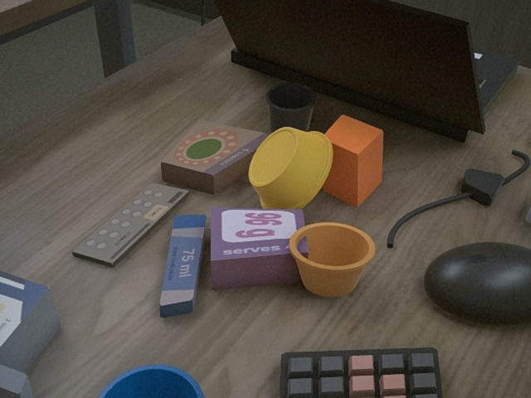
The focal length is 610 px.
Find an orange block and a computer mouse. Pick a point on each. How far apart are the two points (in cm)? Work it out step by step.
Orange block: pixel (355, 177), depth ≈ 59.1 cm
Computer mouse: pixel (470, 291), depth ≈ 48.4 cm
Offset across the image ≈ 12.0 cm
Depth offset = 59.1 - 48.4 = 10.7 cm
Straight-line distance = √(offset across the image² + depth offset²) = √(12.0² + 10.7²) = 16.1 cm
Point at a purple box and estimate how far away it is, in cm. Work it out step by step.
Location: (255, 236)
Edge pixels: (258, 208), (258, 286)
Size in pixels = 286 - 208 = 78 px
Physical size ≈ 7.0 cm
Depth = focal length · physical size / size in pixels = 610 · 7.0 / 78 = 54.7 cm
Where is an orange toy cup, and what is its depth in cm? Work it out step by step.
Location: (338, 241)
Edge pixels: (292, 233), (360, 276)
Size in pixels = √((360 - 292)² + (276 - 233)²) = 80 px
Physical size ≈ 6.5 cm
Depth = focal length · physical size / size in pixels = 610 · 6.5 / 80 = 49.6 cm
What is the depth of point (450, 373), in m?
0.46
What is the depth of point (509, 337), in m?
0.49
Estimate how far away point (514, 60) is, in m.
0.83
